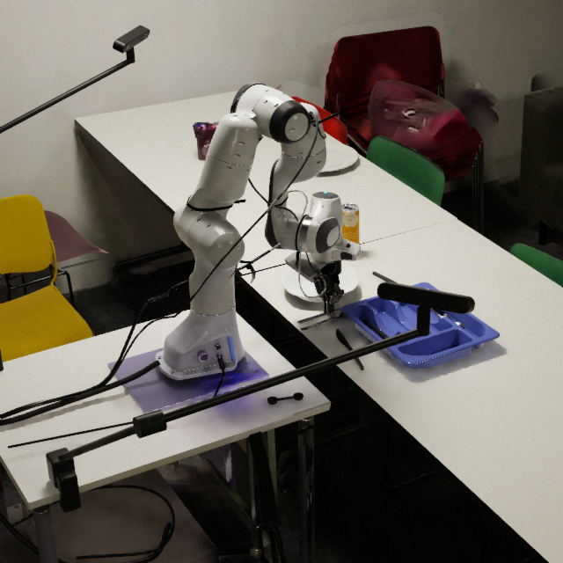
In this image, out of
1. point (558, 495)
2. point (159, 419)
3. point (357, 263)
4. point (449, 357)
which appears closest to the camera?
point (159, 419)

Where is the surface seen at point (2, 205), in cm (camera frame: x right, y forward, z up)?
(-91.1, 421.2, 24.8)

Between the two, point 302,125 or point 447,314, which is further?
point 447,314

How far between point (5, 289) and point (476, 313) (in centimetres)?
227.7

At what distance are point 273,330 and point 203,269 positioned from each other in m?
1.709

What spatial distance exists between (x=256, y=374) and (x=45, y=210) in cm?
194.4

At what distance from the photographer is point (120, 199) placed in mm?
5173

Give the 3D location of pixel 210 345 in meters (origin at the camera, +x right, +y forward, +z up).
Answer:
(-0.173, 3.160, -0.156)

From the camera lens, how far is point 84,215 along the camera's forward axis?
201.83 inches

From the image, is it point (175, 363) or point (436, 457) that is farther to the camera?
point (175, 363)

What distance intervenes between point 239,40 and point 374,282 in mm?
1808

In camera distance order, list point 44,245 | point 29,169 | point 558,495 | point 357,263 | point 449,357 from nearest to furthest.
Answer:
point 558,495 < point 449,357 < point 357,263 < point 44,245 < point 29,169

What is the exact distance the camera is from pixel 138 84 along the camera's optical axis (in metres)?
5.006

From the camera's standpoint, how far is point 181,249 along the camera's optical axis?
523.9 cm

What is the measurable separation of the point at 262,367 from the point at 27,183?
2.031 meters

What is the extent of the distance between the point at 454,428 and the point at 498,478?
0.680 feet

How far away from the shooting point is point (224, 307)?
3.144 metres

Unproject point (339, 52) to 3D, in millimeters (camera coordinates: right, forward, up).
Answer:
(231, 5171, 917)

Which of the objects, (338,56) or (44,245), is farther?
(338,56)

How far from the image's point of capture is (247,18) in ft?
16.772

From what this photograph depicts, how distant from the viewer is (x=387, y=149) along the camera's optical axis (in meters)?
4.557

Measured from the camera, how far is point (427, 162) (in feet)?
14.375

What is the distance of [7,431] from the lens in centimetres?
303.5
